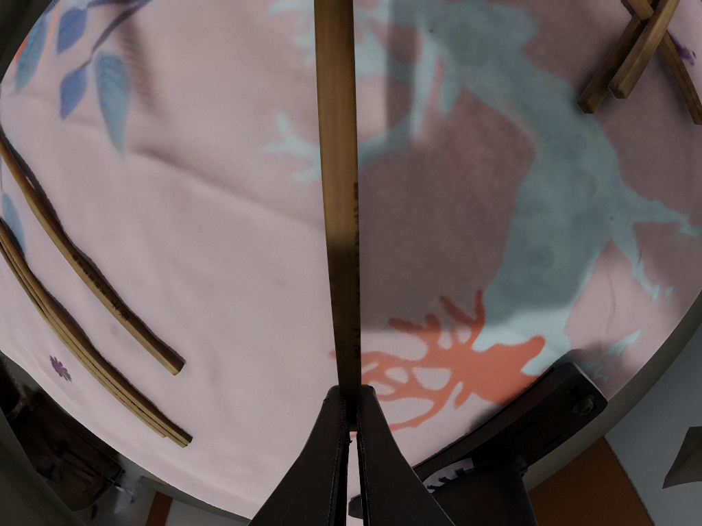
For point x=480, y=38 and point x=146, y=361, which is farther from the camera? point x=146, y=361
Next: the brown wooden stick near x=345, y=185 or point x=319, y=209, which is closer to the camera? brown wooden stick near x=345, y=185
The brown wooden stick near x=345, y=185 and point x=312, y=448: distance? (Unit: cm) 5.8
Can you estimate how far point x=146, y=361 is from point x=480, y=38? (Unit: cm) 21.8
